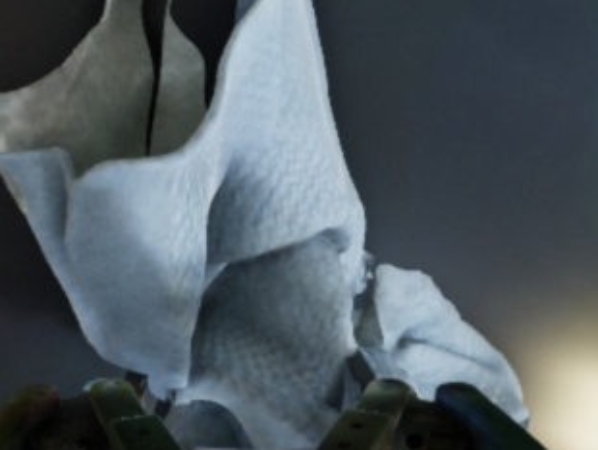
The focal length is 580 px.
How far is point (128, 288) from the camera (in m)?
0.14
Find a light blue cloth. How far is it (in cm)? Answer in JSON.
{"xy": [222, 244], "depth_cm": 16.6}
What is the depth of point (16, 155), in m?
0.14
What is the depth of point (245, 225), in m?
0.17
